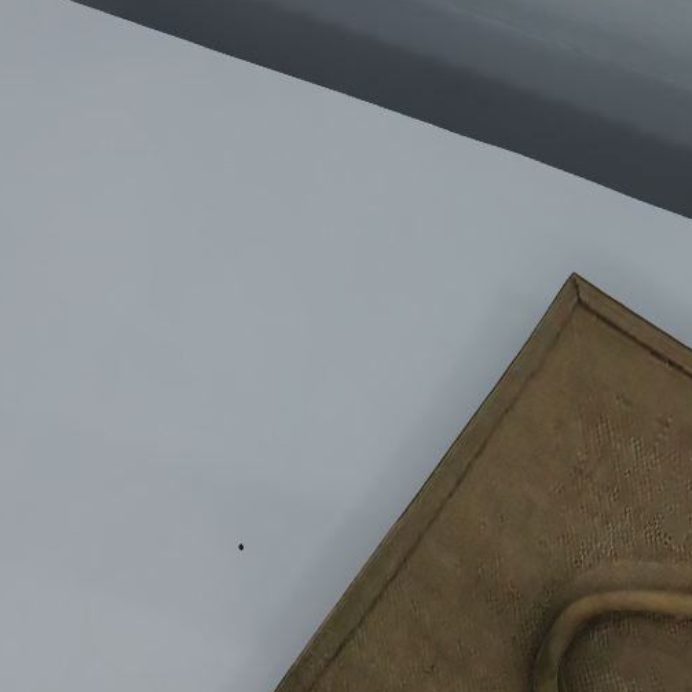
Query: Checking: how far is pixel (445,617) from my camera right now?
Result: 7.9 feet
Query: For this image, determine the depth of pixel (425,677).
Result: 7.8 feet
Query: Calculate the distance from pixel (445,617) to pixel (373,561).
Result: 0.2 feet
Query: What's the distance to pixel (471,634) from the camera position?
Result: 7.8 feet
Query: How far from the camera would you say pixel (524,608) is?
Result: 7.9 feet
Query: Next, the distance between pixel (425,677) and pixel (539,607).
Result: 0.3 feet
